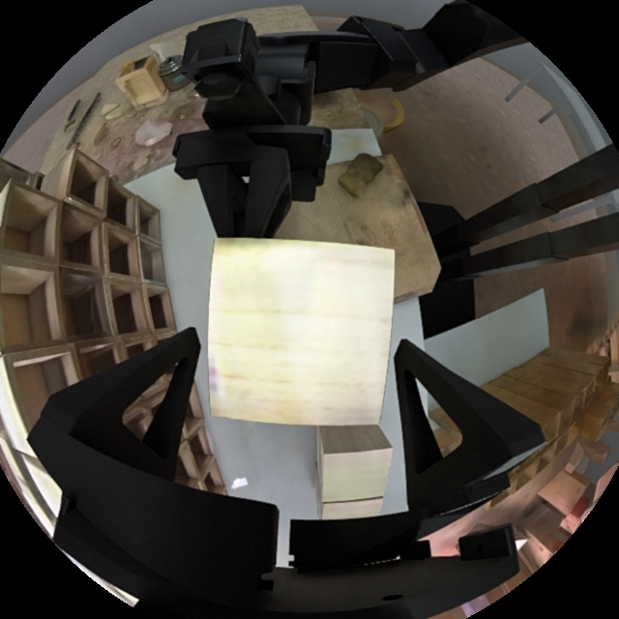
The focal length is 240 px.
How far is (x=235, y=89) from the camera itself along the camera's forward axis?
62 millimetres

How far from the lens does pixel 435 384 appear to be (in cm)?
7.4

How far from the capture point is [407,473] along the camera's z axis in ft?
0.27

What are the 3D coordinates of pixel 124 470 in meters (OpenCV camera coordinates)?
(-0.037, 0.032, 0.029)

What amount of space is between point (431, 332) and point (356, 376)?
912 mm

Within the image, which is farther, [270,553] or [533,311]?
[533,311]

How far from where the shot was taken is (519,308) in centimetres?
68.3

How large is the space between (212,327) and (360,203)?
15.61 inches

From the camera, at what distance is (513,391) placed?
1.785 ft

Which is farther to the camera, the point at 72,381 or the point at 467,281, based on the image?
the point at 467,281

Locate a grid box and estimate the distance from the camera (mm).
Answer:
(74,226), 205 mm

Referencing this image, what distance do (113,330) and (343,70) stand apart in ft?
1.40

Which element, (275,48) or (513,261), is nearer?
(275,48)

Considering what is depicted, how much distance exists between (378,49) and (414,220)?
31.8cm

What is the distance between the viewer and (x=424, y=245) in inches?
16.33

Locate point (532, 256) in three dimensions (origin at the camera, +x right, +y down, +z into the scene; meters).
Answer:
(0.407, -0.096, 0.293)

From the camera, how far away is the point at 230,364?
0.345 ft

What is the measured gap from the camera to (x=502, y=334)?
0.68 metres
